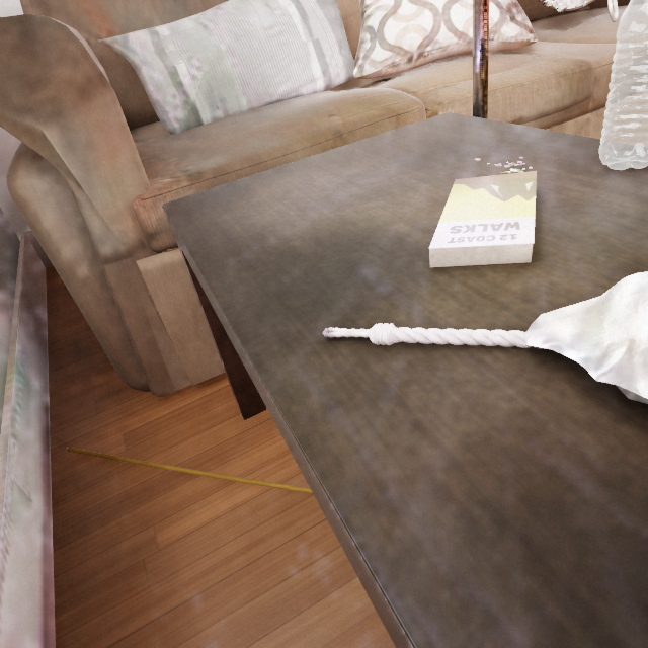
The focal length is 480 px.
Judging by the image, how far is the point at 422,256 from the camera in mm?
465

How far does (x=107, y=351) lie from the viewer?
40.74 inches

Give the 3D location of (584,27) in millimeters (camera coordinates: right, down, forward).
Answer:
(780, -886, 1425)

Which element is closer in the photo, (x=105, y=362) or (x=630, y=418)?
(x=630, y=418)

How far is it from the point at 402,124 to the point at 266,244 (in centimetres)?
58.3

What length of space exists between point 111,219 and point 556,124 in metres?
1.03

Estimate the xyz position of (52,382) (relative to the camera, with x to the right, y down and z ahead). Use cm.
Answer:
(-68.9, 14.8, 120.8)

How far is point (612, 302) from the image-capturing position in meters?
0.28

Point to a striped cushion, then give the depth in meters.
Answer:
(272,45), 1.238 meters

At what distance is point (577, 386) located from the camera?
0.30 m

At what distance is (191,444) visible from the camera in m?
0.94

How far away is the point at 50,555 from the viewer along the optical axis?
781 mm

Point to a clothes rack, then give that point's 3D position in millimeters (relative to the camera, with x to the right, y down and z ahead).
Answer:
(477, 44), at (251, -457, 778)

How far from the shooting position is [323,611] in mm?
647

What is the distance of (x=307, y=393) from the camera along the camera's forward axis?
1.101 feet

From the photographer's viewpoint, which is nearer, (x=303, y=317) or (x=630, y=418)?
(x=630, y=418)

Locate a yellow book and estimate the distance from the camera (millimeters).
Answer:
[473,236], 437 millimeters

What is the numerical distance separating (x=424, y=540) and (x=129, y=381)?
0.97 m

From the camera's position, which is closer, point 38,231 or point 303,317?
point 303,317

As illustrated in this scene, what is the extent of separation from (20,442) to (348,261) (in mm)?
746
